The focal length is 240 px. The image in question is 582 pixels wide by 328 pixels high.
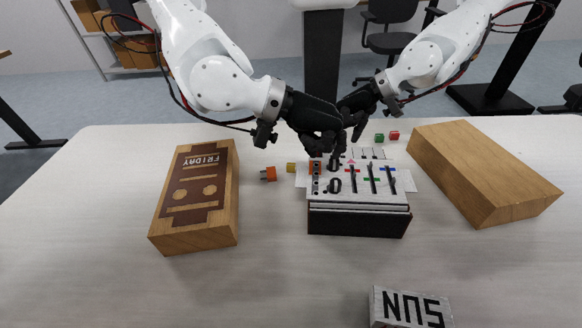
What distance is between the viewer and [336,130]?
1.256 feet

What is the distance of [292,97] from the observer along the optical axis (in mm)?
377

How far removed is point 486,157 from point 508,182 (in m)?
0.076

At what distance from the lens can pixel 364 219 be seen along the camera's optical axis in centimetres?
45.4

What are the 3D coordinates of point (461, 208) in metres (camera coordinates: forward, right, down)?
(0.522, 0.373, 0.097)

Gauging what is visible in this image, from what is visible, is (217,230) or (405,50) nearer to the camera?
(217,230)

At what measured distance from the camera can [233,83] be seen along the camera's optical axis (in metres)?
0.322

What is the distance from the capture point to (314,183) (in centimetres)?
50.7

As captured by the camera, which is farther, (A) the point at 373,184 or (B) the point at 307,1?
(B) the point at 307,1

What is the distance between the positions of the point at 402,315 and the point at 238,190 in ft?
1.369

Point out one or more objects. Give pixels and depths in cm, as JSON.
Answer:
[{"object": "brown panel", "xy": [183, 216], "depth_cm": 45.8}, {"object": "wooden box", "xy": [501, 180], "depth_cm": 48.8}, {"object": "synth", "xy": [367, 219], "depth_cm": 45.2}]

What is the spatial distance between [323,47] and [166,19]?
19.11 inches

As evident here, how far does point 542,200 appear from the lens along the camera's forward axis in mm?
462

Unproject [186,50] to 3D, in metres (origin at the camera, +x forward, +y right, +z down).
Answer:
(0.363, -0.158, -0.172)

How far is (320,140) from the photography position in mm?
401

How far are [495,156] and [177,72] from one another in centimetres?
66.9

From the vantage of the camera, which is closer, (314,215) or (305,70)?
(314,215)

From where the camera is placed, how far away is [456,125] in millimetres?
629
